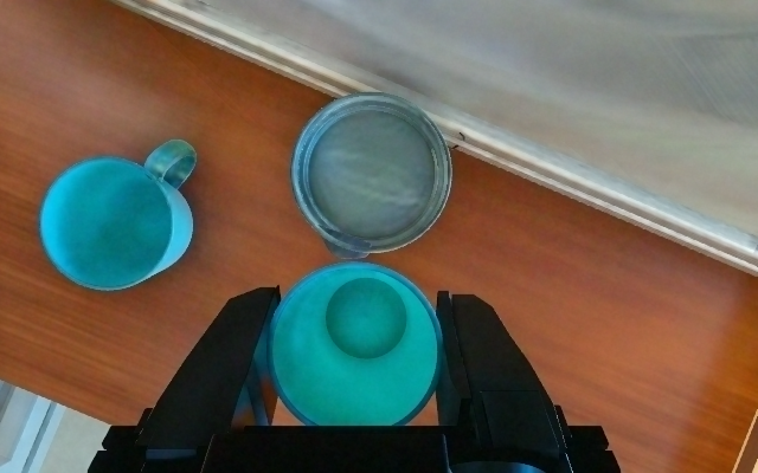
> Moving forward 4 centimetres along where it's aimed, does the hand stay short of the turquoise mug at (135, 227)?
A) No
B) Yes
B
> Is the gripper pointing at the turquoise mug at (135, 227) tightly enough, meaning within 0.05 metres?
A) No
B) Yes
A
